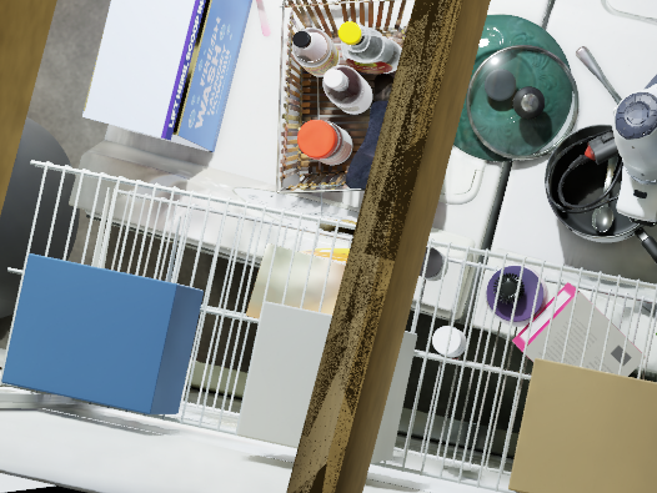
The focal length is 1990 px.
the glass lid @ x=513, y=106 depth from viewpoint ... 10.7ft
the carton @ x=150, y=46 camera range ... 10.4ft
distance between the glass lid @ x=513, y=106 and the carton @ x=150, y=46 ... 2.0ft
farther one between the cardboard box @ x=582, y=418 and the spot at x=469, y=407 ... The spot at x=469, y=407
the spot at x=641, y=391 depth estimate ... 8.1ft
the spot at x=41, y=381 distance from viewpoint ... 8.4ft
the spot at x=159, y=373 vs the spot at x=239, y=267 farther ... The spot at x=239, y=267
